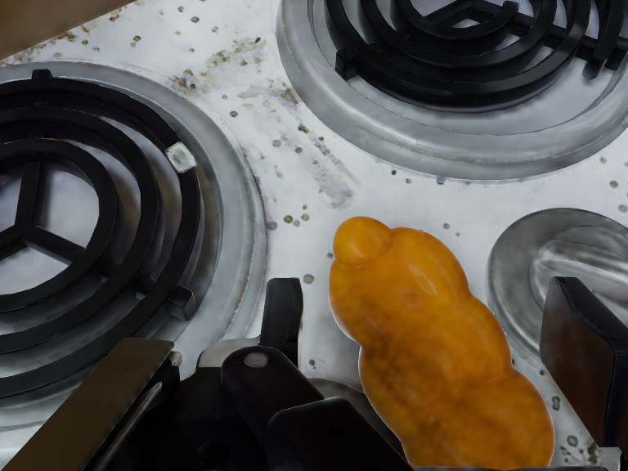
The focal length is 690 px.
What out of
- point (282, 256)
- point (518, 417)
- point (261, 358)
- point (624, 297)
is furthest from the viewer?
point (282, 256)

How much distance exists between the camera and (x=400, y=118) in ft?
0.726

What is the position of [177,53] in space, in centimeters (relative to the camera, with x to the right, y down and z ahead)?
(-4.8, -6.5, 24.7)

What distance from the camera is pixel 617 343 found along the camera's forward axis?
0.131 metres

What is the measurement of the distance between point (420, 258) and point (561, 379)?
0.154 feet

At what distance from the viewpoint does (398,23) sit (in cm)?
23.8

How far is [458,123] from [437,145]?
1.7 cm

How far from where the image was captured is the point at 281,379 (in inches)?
4.46

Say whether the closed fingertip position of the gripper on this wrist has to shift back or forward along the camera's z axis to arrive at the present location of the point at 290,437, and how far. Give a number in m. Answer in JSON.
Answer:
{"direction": "back", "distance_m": 0.078}

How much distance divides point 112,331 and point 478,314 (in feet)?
0.305

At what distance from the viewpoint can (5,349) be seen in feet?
0.568

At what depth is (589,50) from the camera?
23.5cm

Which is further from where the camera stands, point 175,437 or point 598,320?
point 598,320

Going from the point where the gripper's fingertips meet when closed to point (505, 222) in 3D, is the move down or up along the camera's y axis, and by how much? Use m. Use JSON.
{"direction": "up", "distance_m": 0.021}

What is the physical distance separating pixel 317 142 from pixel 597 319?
0.379ft

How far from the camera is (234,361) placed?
119 millimetres

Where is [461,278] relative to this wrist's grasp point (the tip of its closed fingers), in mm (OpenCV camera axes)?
(13, -6, 12)

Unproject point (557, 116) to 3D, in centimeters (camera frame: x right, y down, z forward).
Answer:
(8.1, -4.0, 23.1)

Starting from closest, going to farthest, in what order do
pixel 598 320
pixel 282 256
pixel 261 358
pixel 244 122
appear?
pixel 261 358, pixel 598 320, pixel 282 256, pixel 244 122

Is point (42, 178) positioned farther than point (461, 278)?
Yes

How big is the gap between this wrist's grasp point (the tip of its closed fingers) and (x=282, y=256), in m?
0.054

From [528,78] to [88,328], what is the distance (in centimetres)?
15.2

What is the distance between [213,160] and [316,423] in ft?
0.427

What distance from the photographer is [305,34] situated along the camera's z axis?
0.237m

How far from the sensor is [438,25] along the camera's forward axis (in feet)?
0.755

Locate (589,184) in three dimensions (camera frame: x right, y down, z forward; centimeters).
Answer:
(8.9, -1.6, 22.3)

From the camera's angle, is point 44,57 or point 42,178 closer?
point 42,178
